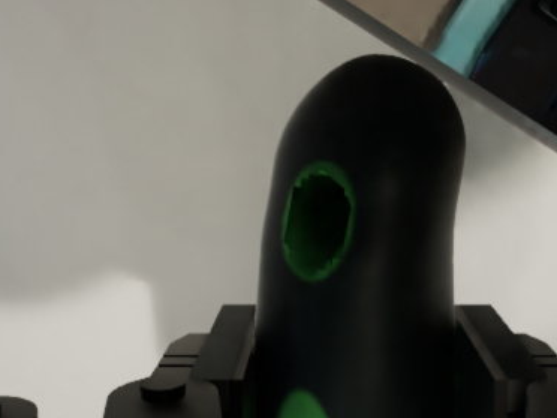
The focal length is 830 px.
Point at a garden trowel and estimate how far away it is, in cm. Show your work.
Pixel: (384, 150)
Edge pixels: (260, 240), (453, 247)
Apparent size = √((453 − 260)² + (247 − 240)²) = 193 px
Actual size ≈ 2.6 cm
Depth = focal length × actual size ÷ apparent size = 830 × 2.6 ÷ 193 = 11.2 cm
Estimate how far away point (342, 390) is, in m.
0.106
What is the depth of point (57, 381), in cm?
20.6
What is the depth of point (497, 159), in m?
0.182
